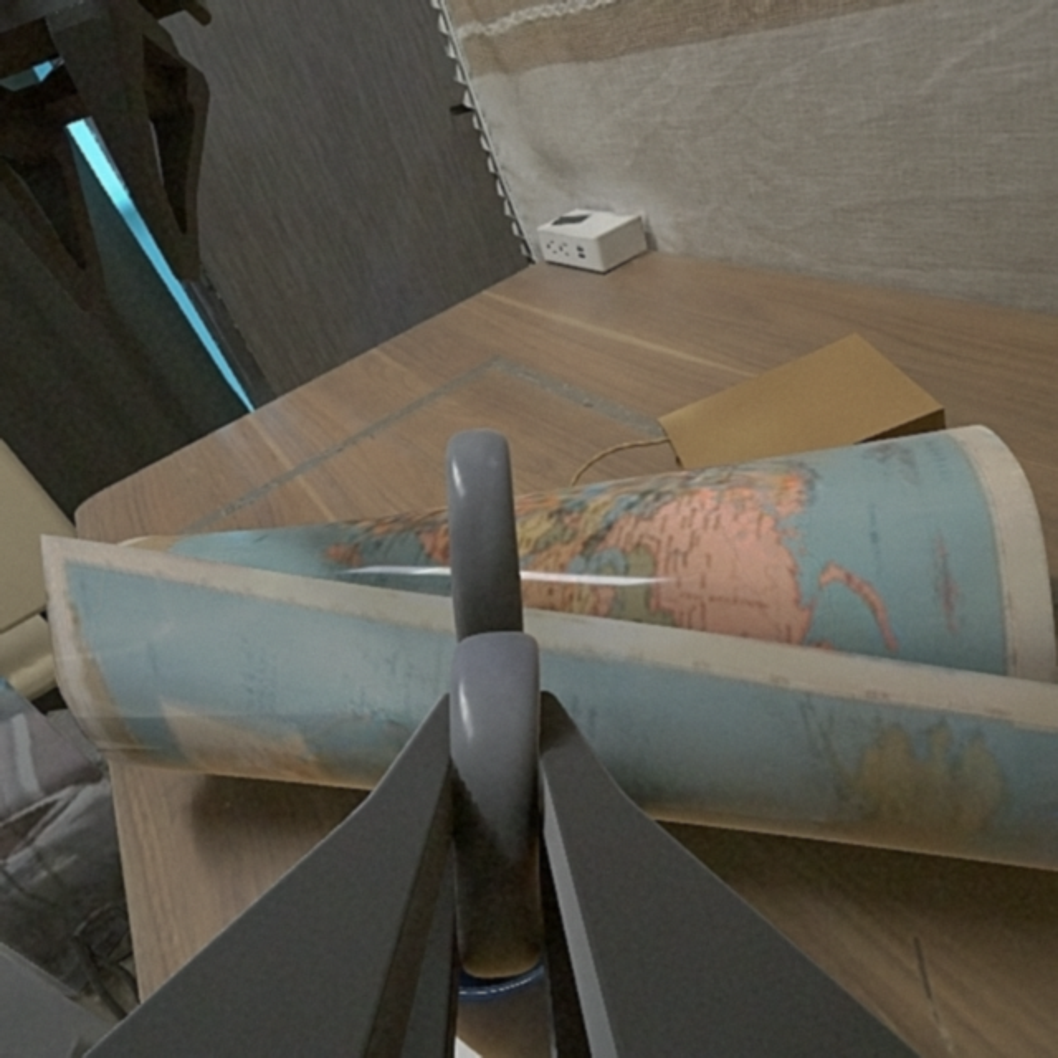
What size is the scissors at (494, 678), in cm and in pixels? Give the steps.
True size ≈ 7.5 cm
Endpoints: (491, 430), (498, 976)
Apparent size = √((498 - 491)² + (976 - 430)²) = 546 px
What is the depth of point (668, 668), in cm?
25.4
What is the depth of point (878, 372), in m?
0.489
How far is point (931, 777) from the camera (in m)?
0.235
